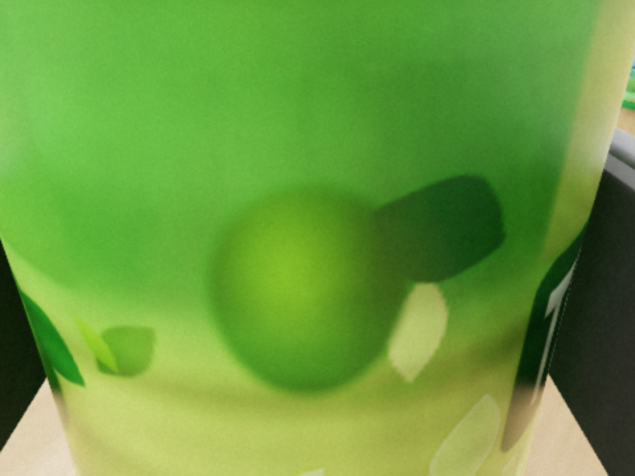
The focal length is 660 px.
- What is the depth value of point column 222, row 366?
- 4.9 cm
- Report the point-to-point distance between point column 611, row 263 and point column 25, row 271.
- 5.4 cm
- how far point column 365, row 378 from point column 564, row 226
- 2.0 cm
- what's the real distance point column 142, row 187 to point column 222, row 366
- 1.5 cm
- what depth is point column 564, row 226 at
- 5.2 cm
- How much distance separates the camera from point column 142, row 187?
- 4.1 cm
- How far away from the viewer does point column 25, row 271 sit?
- 5.5 cm
